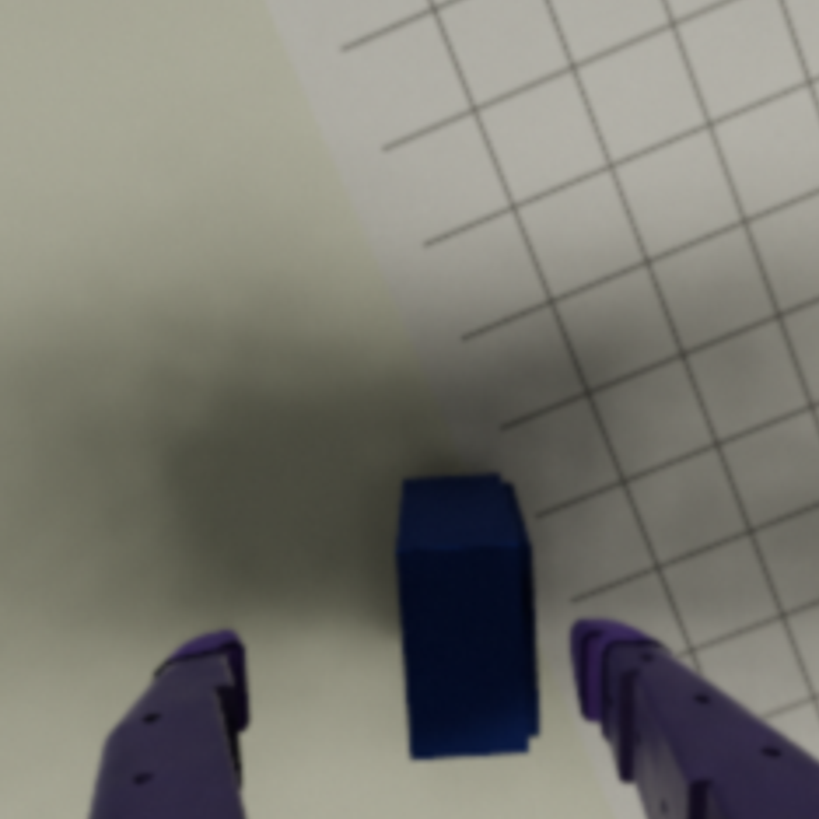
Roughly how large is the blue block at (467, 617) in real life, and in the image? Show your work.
Real size ≈ 4.2 cm
Edge pixels: (459, 476), (476, 755)
Size in pixels = √((476 − 459)² + (755 − 476)²) = 280 px
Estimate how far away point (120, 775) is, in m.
0.07
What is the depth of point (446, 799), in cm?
15.1
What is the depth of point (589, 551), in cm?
14.4
